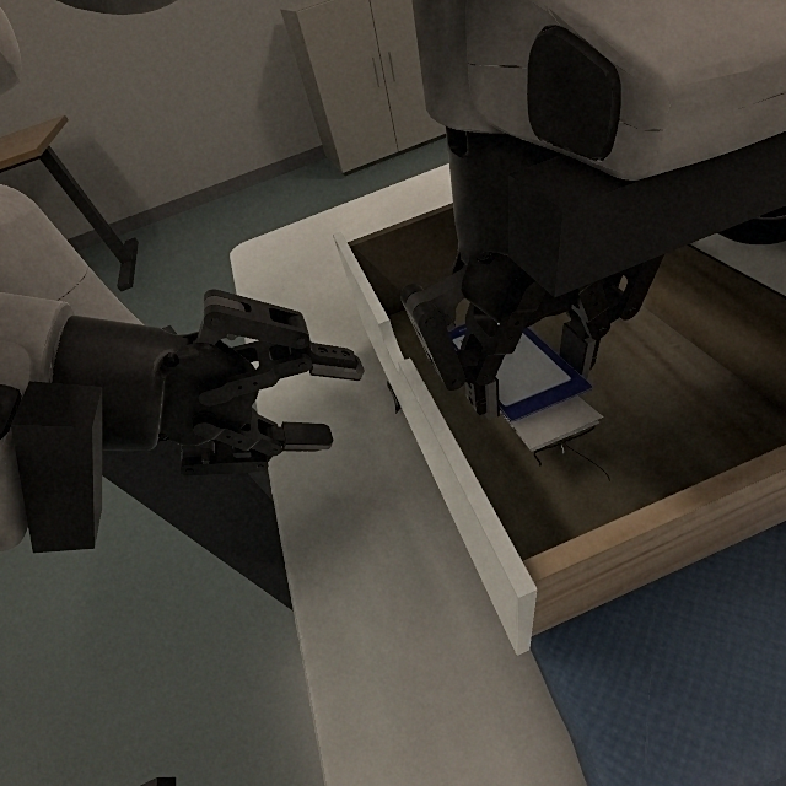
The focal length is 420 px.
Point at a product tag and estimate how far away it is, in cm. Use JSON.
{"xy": [540, 388], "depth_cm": 26.3}
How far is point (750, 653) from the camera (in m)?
0.214
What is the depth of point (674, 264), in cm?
31.2
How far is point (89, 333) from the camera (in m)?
0.218
